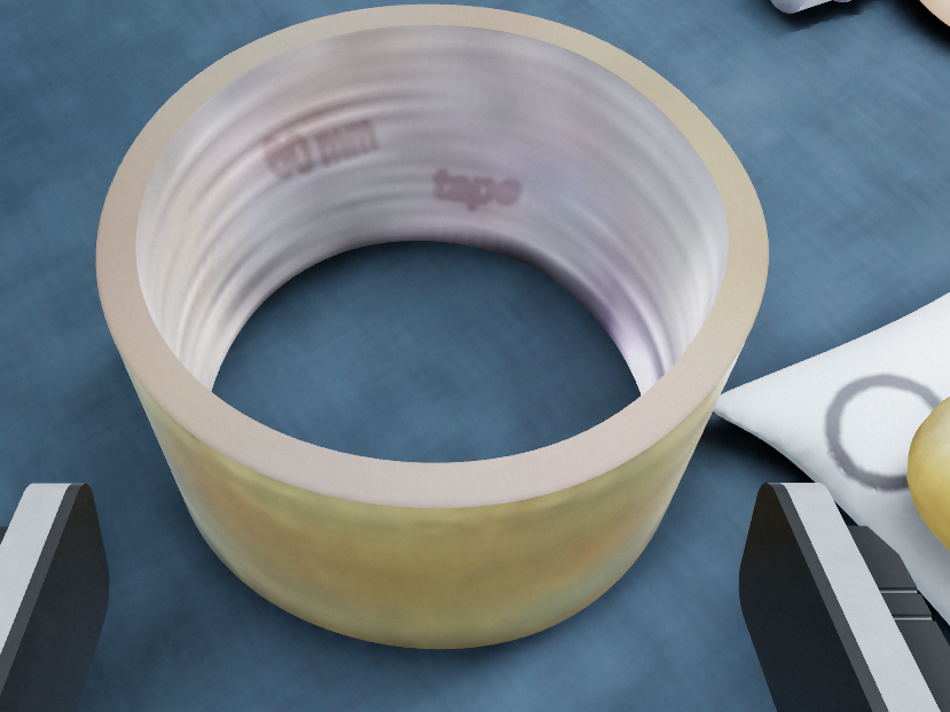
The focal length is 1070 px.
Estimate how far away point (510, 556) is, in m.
0.138
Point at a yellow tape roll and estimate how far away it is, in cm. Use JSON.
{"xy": [389, 158], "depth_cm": 19.2}
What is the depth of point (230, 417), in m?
0.127
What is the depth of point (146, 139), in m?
0.151
